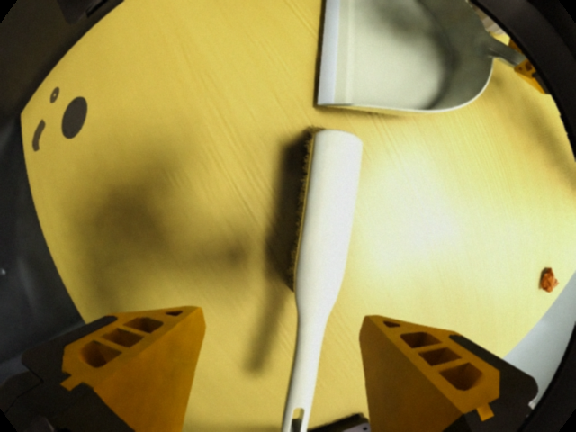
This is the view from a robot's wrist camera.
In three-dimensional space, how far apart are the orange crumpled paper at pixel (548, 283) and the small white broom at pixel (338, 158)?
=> ~0.413 meters.
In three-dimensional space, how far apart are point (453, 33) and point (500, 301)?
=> ~0.354 meters.
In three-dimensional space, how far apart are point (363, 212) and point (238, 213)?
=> ~0.115 meters.
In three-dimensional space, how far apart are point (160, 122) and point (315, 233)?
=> ~0.190 meters.
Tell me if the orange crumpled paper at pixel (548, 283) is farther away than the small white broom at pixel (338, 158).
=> Yes.
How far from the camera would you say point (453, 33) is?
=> ~0.173 meters.
